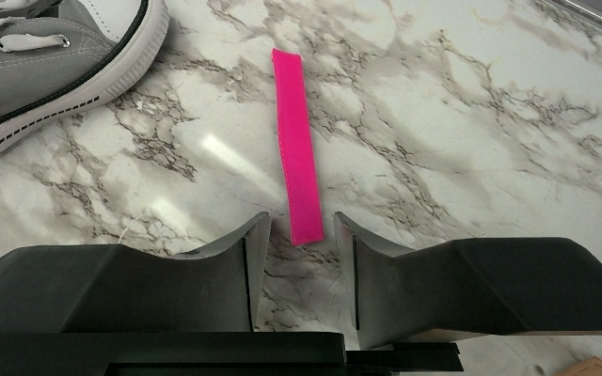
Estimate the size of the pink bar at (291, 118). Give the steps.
Physical size ≈ 15.7 cm
Edge pixels: (283, 51), (308, 242)
Size in pixels = √((308 − 283)² + (242 − 51)²) = 193 px
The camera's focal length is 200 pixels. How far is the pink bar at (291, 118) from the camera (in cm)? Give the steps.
Depth = focal length × physical size ÷ size in pixels = 200 × 15.7 ÷ 193 = 16.3 cm
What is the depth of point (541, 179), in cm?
15.9
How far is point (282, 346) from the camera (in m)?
0.024
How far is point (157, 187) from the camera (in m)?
0.169
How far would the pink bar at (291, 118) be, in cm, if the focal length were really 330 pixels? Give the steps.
Depth = focal length × physical size ÷ size in pixels = 330 × 15.7 ÷ 193 = 26.8 cm
